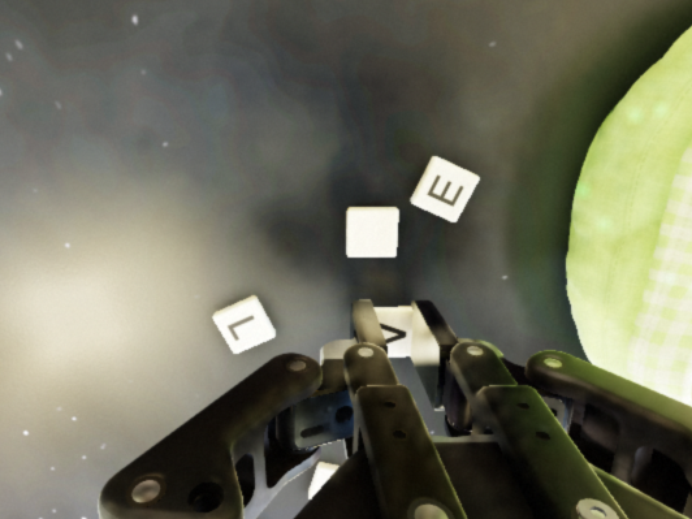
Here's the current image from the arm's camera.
the point at (30, 349) distance to camera (inches): 7
camera range to the point at (241, 169) (inches): 7
the point at (108, 211) vs the point at (567, 463) depth delta (inches): 3
the point at (38, 290) depth (from camera) (inches): 7
the point at (142, 17) camera range (inches): 6
the point at (567, 463) → the point at (337, 255) length (inches): 4
